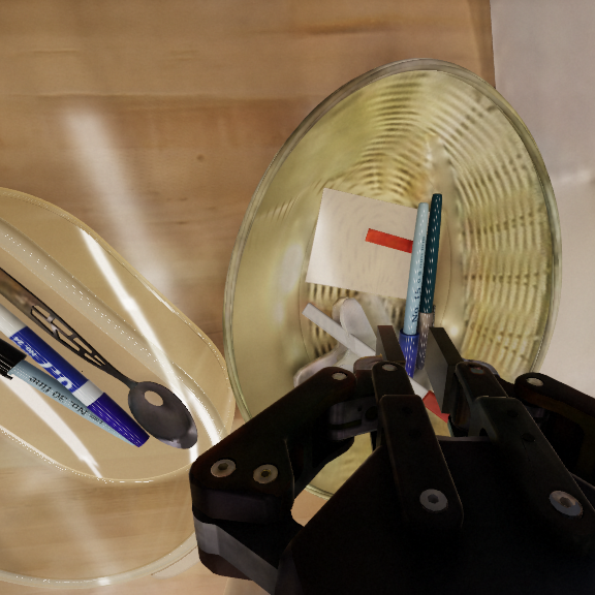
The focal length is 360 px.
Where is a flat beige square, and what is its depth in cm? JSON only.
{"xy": [377, 240], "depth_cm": 22.2}
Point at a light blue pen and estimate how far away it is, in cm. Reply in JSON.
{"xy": [409, 342], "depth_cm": 23.8}
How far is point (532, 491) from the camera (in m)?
0.073
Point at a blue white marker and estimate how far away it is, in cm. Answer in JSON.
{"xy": [95, 398], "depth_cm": 23.5}
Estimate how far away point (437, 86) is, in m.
0.160
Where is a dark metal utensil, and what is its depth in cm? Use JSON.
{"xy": [182, 428], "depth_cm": 25.5}
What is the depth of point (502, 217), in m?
0.195
